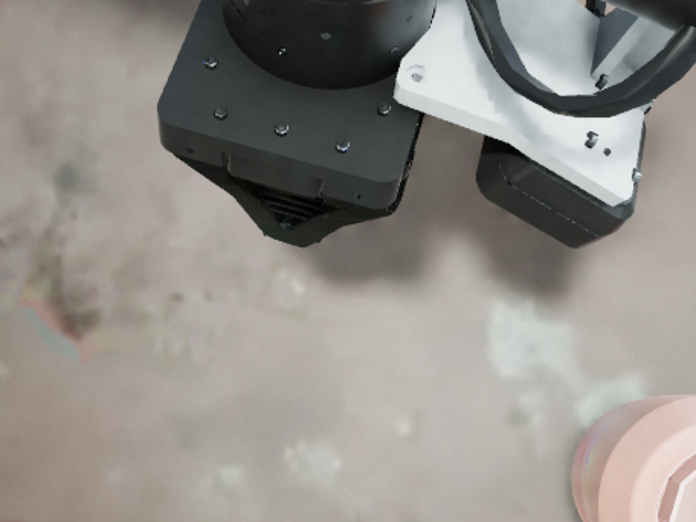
does the camera sit more than 16 centimeters from the spot at pixel column 499, row 107

Yes

Who is nearer to the camera, the spot at pixel column 437, row 95 or the spot at pixel column 371, row 306?

The spot at pixel column 437, row 95

As seen in the photo, which lies farther from the camera: the spot at pixel column 208, row 61 or the spot at pixel column 116, row 328?

The spot at pixel column 116, row 328

Determine whether the spot at pixel column 617, row 182 or the spot at pixel column 177, row 484 is closer to the camera.

The spot at pixel column 617, row 182

